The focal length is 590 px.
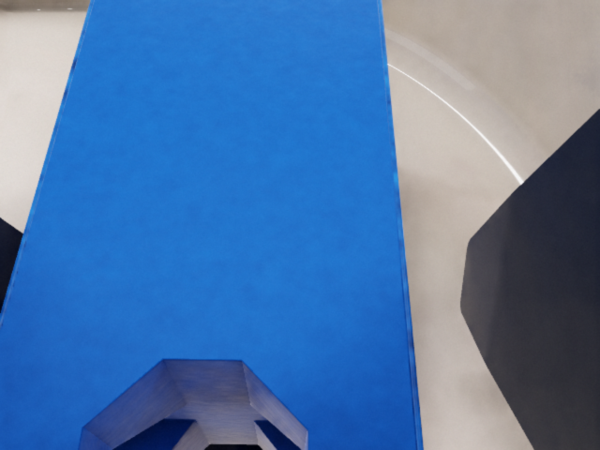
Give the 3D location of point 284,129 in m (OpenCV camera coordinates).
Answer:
(-0.002, -0.012, 0.076)

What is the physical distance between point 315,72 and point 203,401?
46 mm

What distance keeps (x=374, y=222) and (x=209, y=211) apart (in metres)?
0.019

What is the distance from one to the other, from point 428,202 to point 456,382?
1.52 inches

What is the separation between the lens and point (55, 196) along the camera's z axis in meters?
0.070

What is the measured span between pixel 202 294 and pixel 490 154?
91mm

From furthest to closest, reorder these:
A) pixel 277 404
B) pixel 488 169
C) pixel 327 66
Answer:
pixel 488 169, pixel 327 66, pixel 277 404

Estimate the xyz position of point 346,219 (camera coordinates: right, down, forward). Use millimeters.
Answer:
(5, -1, 70)

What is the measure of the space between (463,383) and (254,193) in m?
0.060

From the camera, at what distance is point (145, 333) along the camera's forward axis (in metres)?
0.062

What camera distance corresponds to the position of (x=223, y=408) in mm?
77

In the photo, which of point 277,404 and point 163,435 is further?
point 163,435

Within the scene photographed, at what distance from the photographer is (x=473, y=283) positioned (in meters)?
0.083

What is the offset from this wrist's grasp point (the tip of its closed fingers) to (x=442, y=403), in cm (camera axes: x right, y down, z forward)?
(3.2, 2.5, 1.7)

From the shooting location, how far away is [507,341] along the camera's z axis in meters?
0.070

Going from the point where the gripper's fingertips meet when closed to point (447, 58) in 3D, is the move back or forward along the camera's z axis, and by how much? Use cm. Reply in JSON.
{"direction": "forward", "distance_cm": 5.2}

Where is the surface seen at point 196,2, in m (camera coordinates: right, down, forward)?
(-0.015, -0.033, 0.089)

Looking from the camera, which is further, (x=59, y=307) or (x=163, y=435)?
(x=163, y=435)

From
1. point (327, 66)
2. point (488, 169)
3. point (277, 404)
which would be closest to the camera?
point (277, 404)

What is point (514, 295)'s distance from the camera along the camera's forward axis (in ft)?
0.223

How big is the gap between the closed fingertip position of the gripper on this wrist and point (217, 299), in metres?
0.024

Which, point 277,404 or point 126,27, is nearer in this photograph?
point 277,404

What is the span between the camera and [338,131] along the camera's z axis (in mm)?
76

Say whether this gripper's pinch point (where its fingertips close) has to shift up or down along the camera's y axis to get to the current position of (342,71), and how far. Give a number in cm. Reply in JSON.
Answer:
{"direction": "up", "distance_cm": 2.8}

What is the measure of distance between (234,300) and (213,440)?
4.2 centimetres

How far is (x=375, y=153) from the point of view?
0.075 m

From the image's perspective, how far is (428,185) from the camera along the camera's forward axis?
0.129 meters
